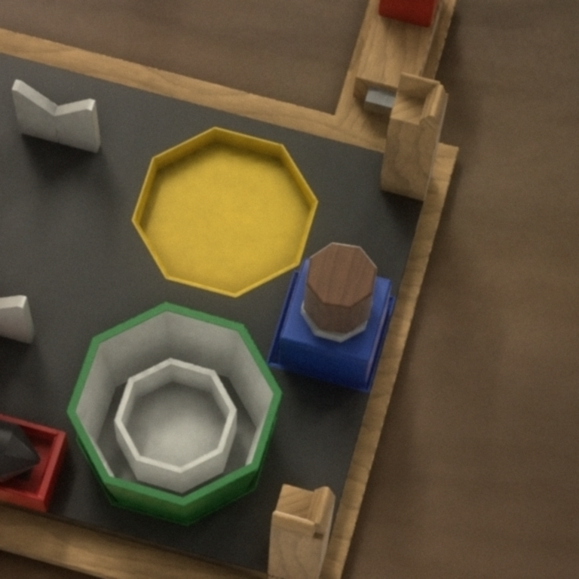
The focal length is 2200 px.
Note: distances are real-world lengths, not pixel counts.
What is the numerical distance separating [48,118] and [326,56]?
0.333 ft

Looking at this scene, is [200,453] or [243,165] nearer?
[200,453]

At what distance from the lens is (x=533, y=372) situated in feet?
2.28

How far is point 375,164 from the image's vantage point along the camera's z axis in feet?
2.32

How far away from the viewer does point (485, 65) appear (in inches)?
28.99

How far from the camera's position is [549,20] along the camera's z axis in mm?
743

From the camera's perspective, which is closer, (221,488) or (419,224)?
(221,488)

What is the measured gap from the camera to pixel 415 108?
2.157ft

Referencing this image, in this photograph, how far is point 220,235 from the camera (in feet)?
2.31

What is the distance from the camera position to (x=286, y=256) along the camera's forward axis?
2.302 feet

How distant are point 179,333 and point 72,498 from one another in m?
0.06

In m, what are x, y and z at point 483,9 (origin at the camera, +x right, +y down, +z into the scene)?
(0.066, -0.095, 0.744)

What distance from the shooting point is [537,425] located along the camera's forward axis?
689 millimetres

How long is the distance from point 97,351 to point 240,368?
4.5 cm

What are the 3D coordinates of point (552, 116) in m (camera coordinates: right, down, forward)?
(0.087, -0.057, 0.730)

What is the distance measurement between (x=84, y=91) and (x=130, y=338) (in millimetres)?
97

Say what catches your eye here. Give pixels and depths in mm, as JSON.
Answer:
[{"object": "brown cylinder", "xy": [336, 291], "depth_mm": 639}]

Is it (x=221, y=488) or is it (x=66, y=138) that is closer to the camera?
(x=221, y=488)
